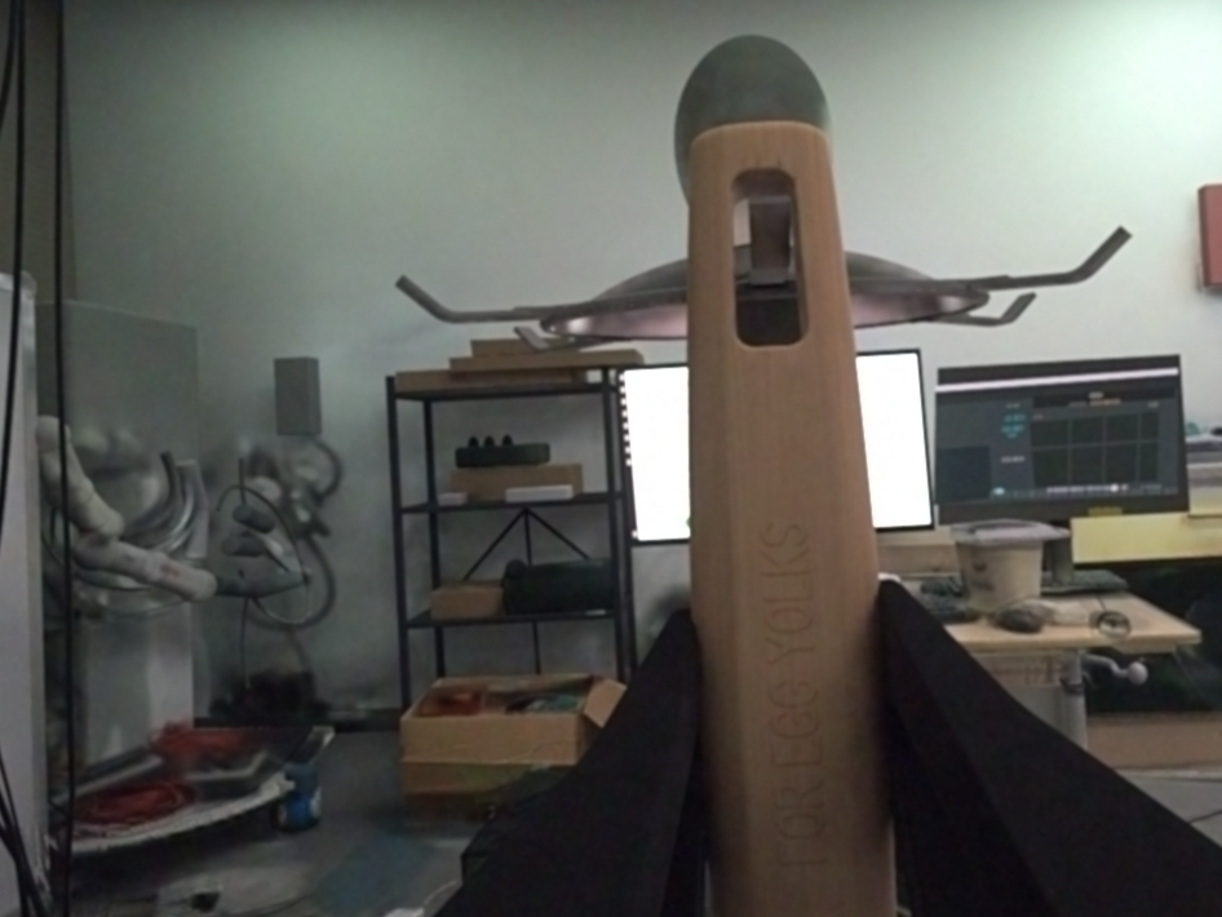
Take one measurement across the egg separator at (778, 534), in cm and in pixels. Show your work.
Real size ≈ 2.2 cm
Endpoints: (688, 539), (874, 529)
Apparent size = √((874 − 688)² + (539 − 529)²) = 186 px
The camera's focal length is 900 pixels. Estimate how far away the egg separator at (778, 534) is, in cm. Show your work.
Distance from the camera = focal length × real size ÷ apparent size = 900 × 2.2 ÷ 186 = 10.6 cm
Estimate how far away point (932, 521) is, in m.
1.75
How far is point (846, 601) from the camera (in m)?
0.10
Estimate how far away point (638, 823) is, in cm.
6.9
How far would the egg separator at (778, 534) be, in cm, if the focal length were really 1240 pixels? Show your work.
Distance from the camera = focal length × real size ÷ apparent size = 1240 × 2.2 ÷ 186 = 14.7 cm
